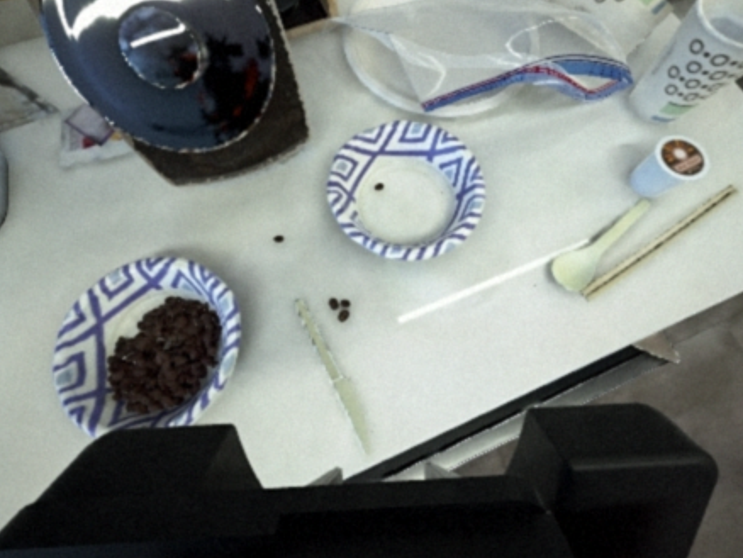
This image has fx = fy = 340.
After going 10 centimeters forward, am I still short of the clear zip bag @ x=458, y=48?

Yes.

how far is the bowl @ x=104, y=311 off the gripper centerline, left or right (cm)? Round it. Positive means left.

24

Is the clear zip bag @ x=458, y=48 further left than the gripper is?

No.

